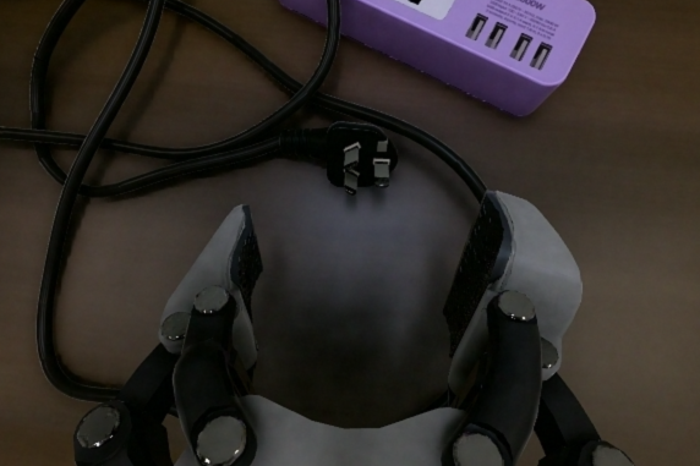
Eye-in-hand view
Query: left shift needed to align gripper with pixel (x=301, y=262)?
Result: Yes.
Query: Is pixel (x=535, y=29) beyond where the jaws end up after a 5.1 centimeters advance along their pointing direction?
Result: Yes.
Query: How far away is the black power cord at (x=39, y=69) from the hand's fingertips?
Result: 19.8 centimeters.
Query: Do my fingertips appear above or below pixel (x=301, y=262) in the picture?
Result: Above.
